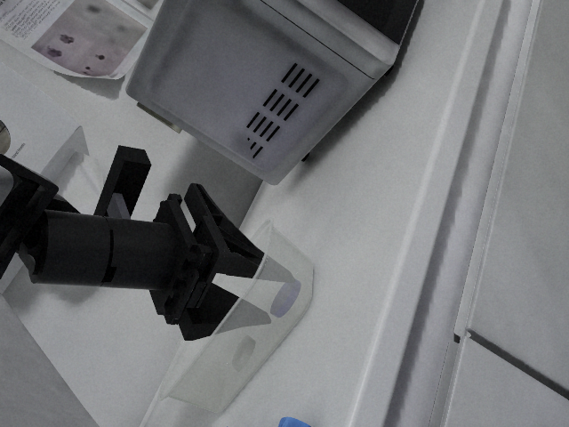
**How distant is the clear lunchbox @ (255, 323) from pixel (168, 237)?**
Around 100 millimetres.

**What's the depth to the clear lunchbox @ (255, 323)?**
It's 530 millimetres away.

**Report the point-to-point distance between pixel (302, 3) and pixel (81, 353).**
Close to 538 millimetres.

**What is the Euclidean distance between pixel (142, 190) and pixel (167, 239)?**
The distance is about 497 millimetres.

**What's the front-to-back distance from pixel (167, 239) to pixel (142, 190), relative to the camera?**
478 millimetres behind.

